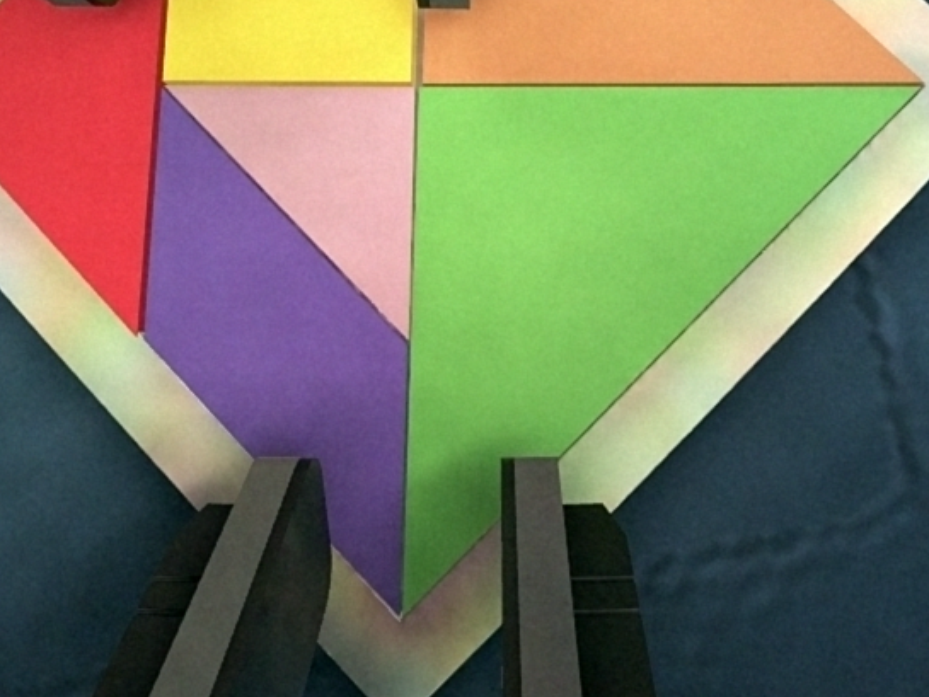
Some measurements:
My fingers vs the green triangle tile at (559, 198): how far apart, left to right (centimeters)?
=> From here, 1.9cm right.
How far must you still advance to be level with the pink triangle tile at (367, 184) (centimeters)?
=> Estimated 3.6cm.
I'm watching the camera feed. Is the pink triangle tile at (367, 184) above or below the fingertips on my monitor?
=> The pink triangle tile at (367, 184) appears above the fingertips in the picture.
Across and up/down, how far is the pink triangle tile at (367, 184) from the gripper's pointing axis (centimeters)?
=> Move 0.8cm left and 3.2cm up.
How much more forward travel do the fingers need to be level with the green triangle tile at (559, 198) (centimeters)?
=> Estimated 3.5cm.
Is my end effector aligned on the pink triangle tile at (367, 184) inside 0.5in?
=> nope
